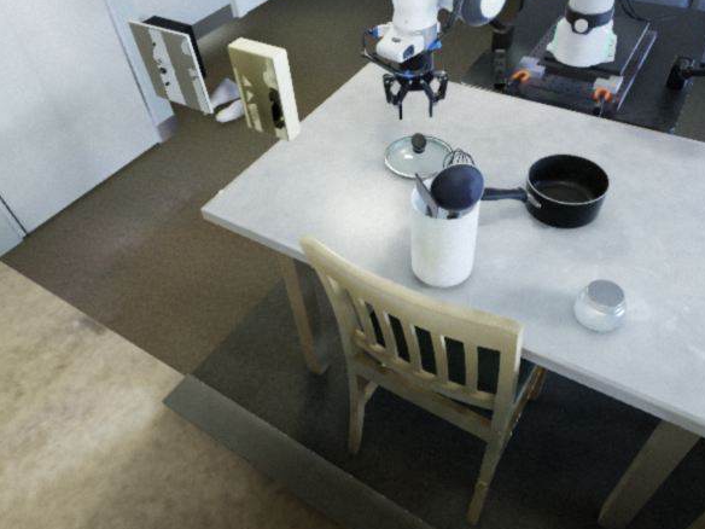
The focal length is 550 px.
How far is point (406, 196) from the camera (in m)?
1.259
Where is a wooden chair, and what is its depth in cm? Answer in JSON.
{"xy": [438, 341], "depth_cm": 99.9}
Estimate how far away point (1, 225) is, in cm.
227.9
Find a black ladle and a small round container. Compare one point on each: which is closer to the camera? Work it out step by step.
Black ladle: at (454, 190), depth: about 81.3 cm
Small round container: at (581, 313), depth: about 97.3 cm
Compare the depths: 81.3 < 97.3
Closer to the camera: black ladle
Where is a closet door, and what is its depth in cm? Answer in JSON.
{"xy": [47, 35], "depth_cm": 216.2}
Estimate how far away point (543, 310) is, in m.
1.014
